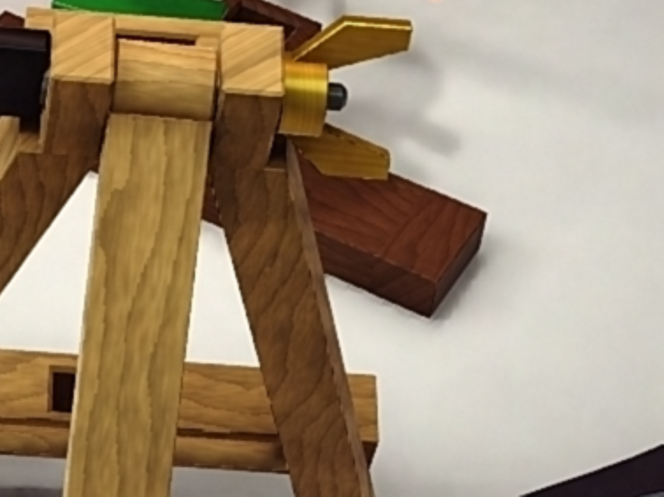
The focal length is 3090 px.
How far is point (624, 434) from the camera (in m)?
0.78
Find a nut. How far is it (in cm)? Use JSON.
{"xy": [303, 100], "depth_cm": 58.9}
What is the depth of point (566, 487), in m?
0.66
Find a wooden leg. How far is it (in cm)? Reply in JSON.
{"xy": [153, 338], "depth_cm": 59.6}
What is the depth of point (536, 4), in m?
0.93
